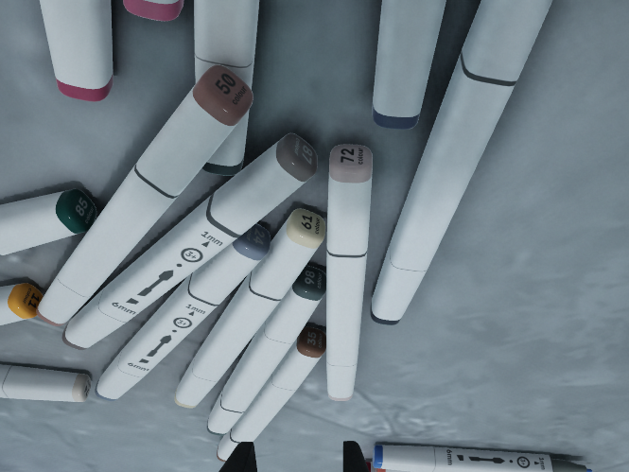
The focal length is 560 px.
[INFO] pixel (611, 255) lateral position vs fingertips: 11 cm right
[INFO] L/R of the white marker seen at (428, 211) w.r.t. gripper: Right
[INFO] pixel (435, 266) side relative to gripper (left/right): Right
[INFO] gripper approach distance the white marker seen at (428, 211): 7 cm
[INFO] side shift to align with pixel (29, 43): 7 cm left
